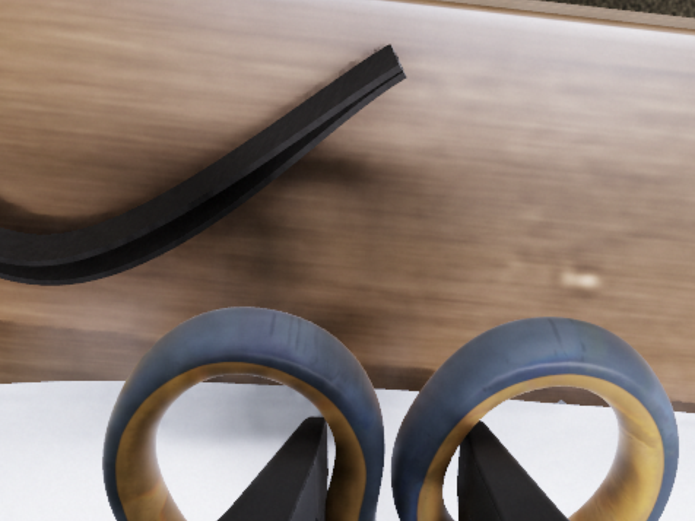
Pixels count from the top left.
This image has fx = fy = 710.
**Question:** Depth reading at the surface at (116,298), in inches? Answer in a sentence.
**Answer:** From the lens, the surface at (116,298) is about 7.2 inches away.

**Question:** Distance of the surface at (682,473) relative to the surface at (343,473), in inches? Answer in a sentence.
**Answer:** The surface at (343,473) and the surface at (682,473) sit about 5.4 inches from each other.

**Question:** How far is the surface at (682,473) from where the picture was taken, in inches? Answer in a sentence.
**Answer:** From the viewpoint of this photo, the surface at (682,473) is 7.7 inches away.

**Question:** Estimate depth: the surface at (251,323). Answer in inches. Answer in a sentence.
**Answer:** From the viewpoint of this photo, the surface at (251,323) is 3.6 inches away.

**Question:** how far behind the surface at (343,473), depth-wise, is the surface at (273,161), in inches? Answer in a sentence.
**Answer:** Along the optical axis, the surface at (273,161) is offset behind the surface at (343,473) by 2.1 inches.

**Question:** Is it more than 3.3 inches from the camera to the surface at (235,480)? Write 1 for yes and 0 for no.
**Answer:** 1

